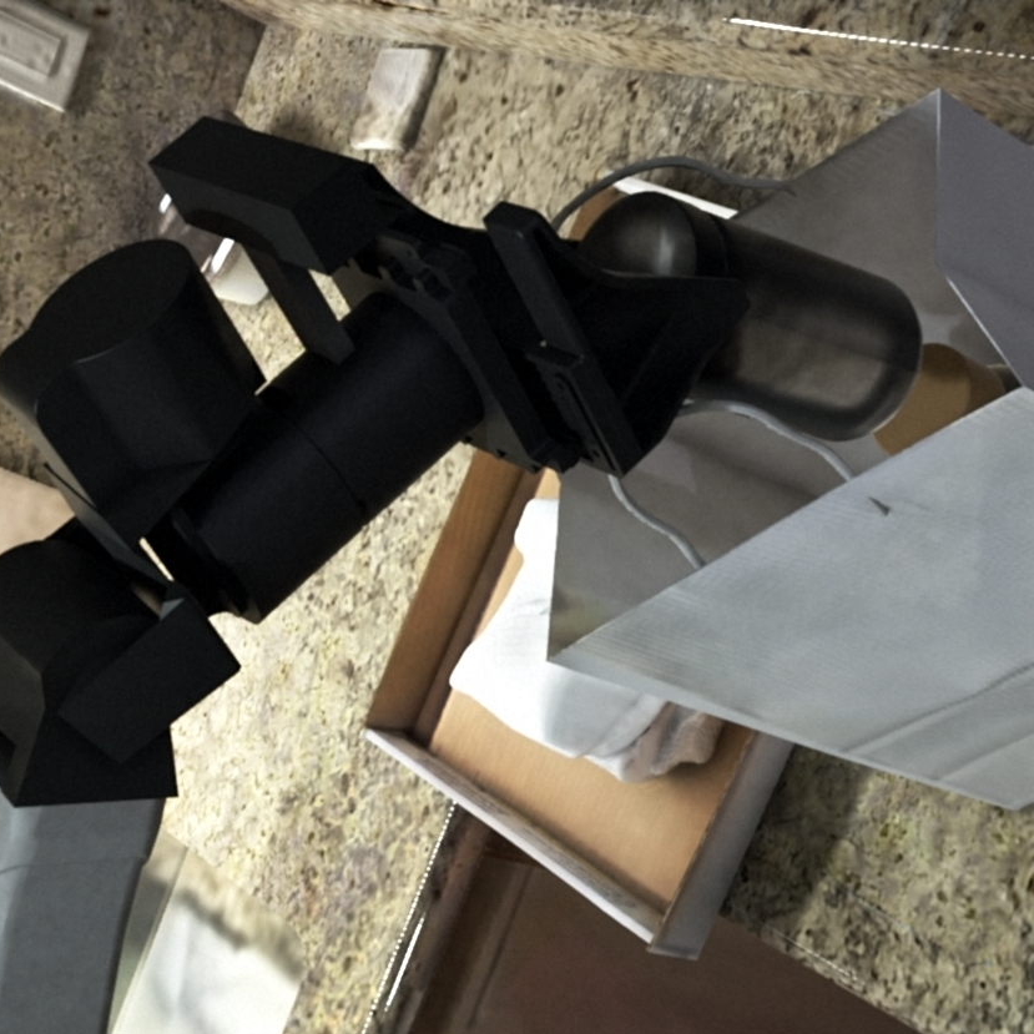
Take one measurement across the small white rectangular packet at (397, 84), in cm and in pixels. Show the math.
Real size ≈ 8.0 cm
Opposite edges: (378, 148), (410, 47)
Size in pixels = √((410 - 378)² + (148 - 47)²) = 106 px
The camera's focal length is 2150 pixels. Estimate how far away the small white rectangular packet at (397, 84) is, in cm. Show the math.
Distance = focal length × real size / size in pixels = 2150 × 8.0 / 106 = 162.3 cm
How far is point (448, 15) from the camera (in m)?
1.462
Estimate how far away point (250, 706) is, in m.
1.630
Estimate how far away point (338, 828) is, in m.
1.512
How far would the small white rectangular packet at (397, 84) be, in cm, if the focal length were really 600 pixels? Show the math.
Distance = focal length × real size / size in pixels = 600 × 8.0 / 106 = 45.3 cm
